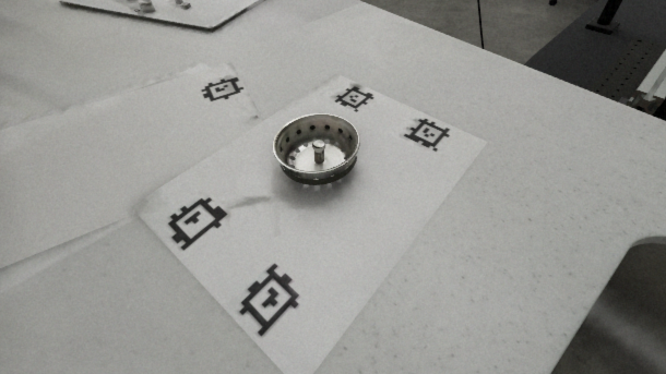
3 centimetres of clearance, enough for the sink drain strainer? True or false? False.
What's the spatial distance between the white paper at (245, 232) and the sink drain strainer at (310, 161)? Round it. About 9 centimetres.
